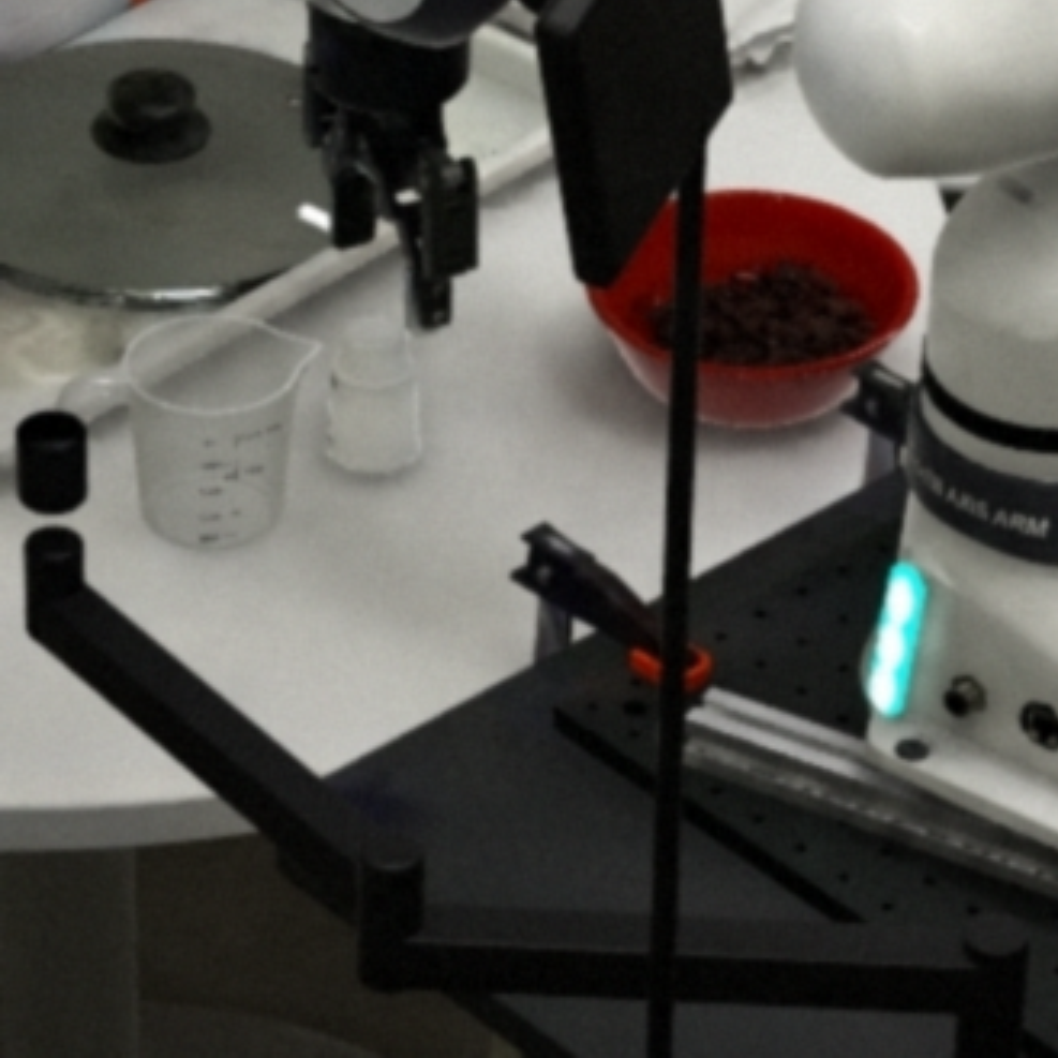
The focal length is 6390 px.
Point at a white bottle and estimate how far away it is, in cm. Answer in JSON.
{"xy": [374, 403], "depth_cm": 304.0}
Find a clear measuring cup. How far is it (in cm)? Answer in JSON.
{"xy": [239, 435], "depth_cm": 296.2}
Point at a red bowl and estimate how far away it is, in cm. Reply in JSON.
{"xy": [760, 223], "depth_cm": 318.8}
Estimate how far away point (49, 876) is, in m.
3.386
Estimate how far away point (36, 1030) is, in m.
3.447
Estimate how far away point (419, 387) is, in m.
3.128
